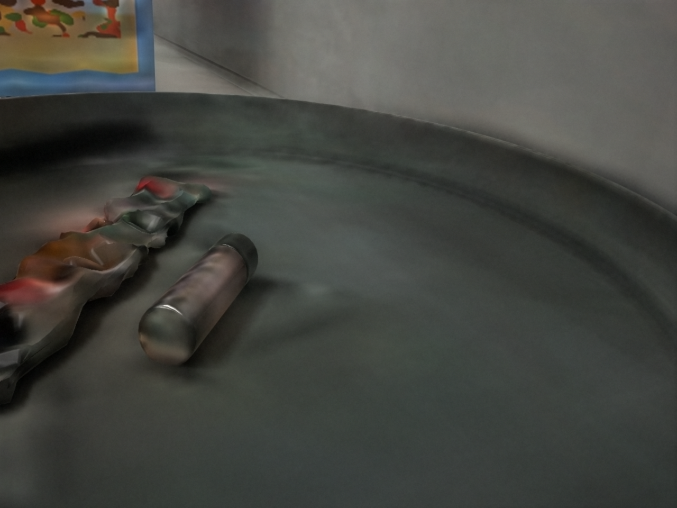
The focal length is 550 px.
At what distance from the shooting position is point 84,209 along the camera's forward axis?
0.650 feet

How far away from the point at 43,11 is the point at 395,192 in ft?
0.902

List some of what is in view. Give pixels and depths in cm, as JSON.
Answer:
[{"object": "wrapper", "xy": [79, 277], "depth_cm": 14.1}, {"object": "battery", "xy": [217, 282], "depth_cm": 13.7}]

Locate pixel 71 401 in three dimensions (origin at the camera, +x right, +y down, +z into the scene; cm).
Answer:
(-5.4, 3.0, 11.3)

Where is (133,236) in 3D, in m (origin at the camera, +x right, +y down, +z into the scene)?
(-0.065, -0.005, 0.174)

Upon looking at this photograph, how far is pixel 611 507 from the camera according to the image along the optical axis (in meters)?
0.101

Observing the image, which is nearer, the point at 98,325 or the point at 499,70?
the point at 98,325

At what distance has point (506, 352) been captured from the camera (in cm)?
14.4

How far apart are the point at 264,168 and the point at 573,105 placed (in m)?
0.135

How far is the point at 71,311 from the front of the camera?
0.424 ft

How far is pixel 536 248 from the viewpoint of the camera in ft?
0.675

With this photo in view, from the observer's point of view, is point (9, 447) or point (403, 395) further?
point (403, 395)

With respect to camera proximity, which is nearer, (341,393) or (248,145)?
(341,393)

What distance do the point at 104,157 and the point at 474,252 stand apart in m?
0.166

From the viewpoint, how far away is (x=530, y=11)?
8.64 inches

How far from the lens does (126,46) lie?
389 millimetres

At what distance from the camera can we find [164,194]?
0.208 meters
